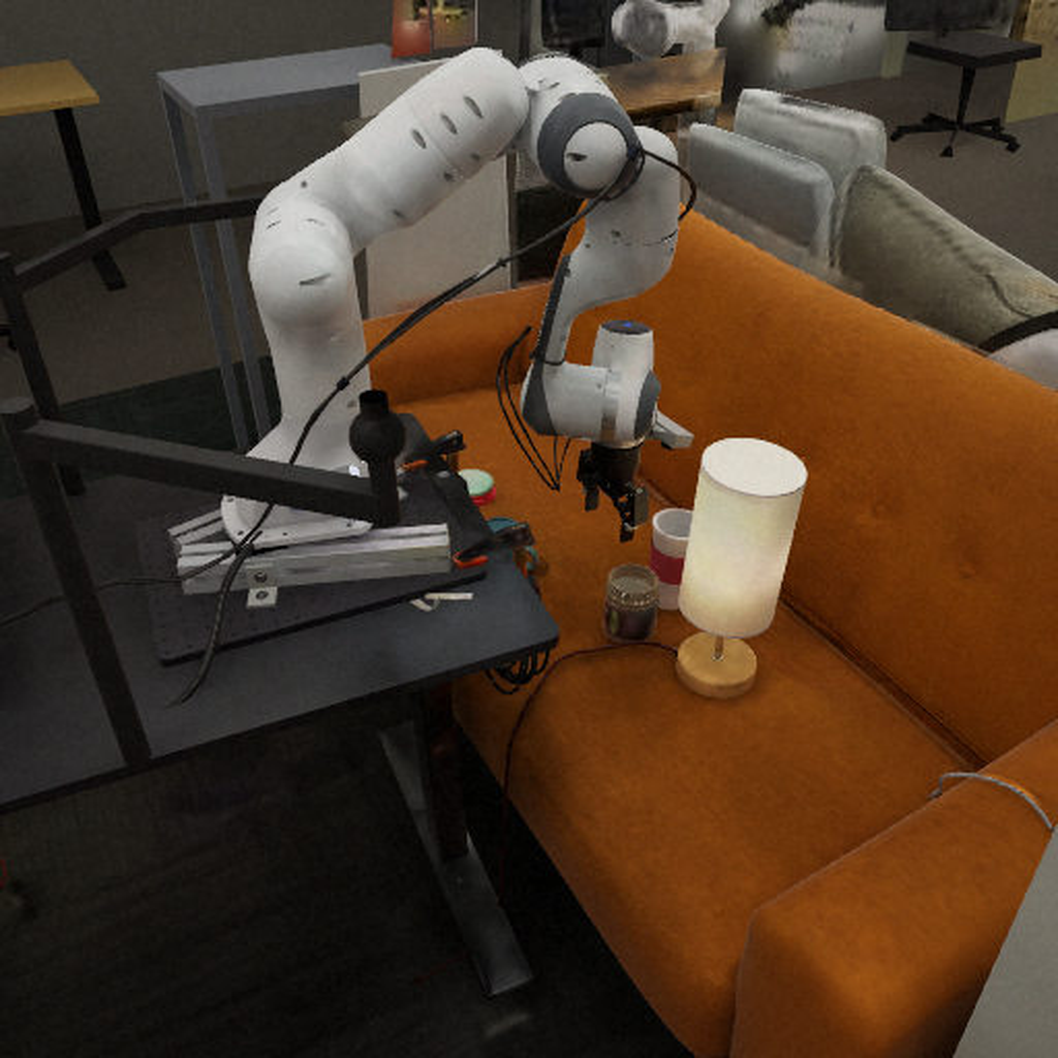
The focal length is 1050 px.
Which is physically bigger? the white table lamp at (x=732, y=476) or the cylindrical container at (x=631, y=587)
(1) the cylindrical container
(2) the white table lamp
(2)
Do you know how wide the cylindrical container at (x=631, y=587) is?
(1) 0.04m
(2) 0.08m
(3) 0.36m
(4) 0.17m
(2)
How broad is the white table lamp at (x=732, y=476)?
(1) 0.07m
(2) 0.14m
(2)
